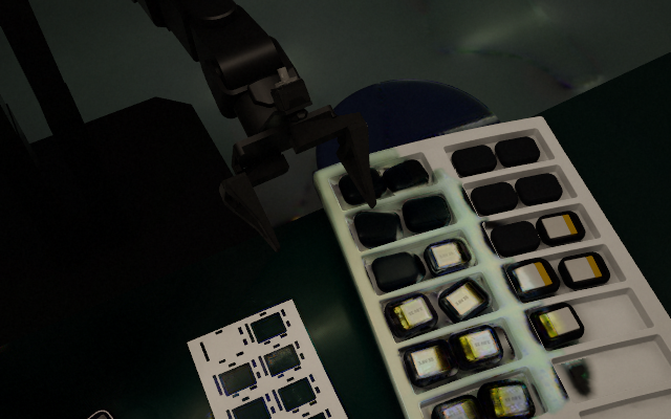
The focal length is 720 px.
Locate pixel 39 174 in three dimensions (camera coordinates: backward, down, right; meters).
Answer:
(-1.164, -0.057, -0.479)

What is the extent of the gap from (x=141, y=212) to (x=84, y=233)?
0.12 metres

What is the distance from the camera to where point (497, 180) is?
0.84 meters

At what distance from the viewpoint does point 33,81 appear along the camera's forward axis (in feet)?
3.39

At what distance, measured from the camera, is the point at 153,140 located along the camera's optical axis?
154.5 centimetres

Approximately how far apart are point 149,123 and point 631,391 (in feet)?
3.88

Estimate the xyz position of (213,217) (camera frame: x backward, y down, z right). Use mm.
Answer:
(-1427, 16, -242)

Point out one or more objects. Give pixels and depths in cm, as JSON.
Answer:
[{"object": "open black casing", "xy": [405, 309], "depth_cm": 73.7}, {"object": "white sheet", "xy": [224, 345], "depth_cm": 73.7}]

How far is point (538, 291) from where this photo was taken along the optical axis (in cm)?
74.7

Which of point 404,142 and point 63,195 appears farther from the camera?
point 63,195

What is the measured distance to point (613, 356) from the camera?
2.360 ft

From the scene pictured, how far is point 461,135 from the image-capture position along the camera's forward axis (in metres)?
0.88

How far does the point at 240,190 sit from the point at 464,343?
27.0 centimetres

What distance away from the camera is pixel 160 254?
1379 mm

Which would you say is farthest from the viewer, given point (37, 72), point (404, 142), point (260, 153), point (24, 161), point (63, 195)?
point (63, 195)

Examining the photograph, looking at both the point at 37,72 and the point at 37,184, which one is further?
the point at 37,184

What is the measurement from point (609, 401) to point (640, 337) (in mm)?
79

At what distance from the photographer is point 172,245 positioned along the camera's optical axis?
1390 millimetres
